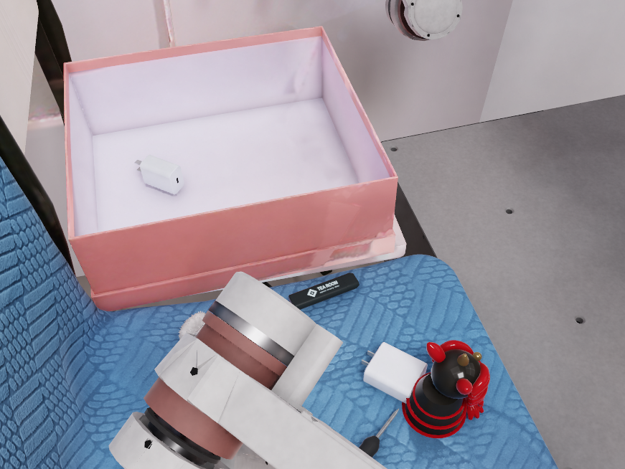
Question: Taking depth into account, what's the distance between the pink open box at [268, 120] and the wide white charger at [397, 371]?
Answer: Approx. 446 millimeters

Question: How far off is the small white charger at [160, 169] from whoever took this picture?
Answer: Approx. 808 millimeters

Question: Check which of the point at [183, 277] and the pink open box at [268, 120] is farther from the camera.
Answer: The pink open box at [268, 120]

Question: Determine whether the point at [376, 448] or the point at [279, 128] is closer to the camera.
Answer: The point at [376, 448]

